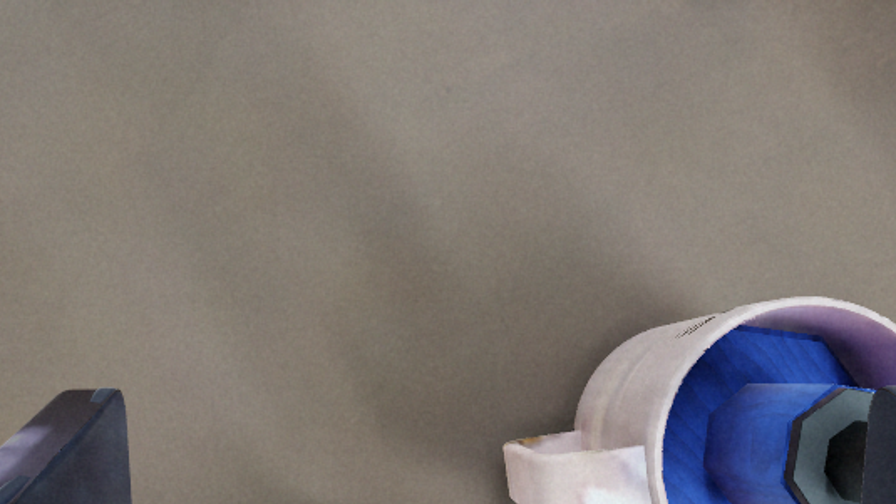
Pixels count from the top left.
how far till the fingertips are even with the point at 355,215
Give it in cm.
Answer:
26.1
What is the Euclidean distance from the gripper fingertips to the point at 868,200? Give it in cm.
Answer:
31.5
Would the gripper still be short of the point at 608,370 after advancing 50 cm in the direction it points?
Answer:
Nope.
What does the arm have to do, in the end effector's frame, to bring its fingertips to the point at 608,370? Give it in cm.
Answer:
5.4 to the right / 5.2 down / 23.2 forward
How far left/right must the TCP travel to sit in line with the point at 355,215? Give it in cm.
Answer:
2.5 to the left
